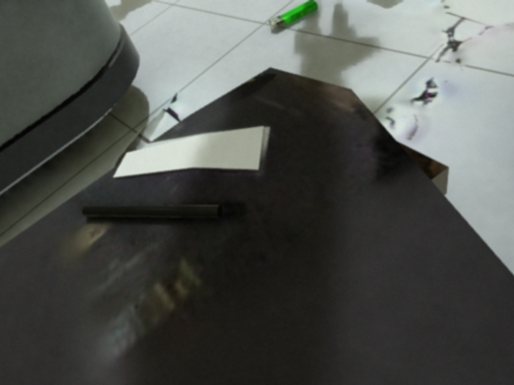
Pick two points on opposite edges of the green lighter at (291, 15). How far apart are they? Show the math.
Actual size ≈ 8.4 cm
Edges: (270, 26), (316, 3)
Size in pixels = √((316 − 270)² + (26 − 3)²) = 51 px
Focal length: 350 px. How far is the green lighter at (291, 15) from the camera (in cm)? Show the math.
Depth = focal length × actual size ÷ size in pixels = 350 × 8.4 ÷ 51 = 57.6 cm
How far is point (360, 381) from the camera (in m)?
0.17
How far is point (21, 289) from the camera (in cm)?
27.3
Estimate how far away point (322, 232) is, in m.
0.22
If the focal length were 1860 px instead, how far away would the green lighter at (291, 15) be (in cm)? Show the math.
Depth = focal length × actual size ÷ size in pixels = 1860 × 8.4 ÷ 51 = 306.4 cm
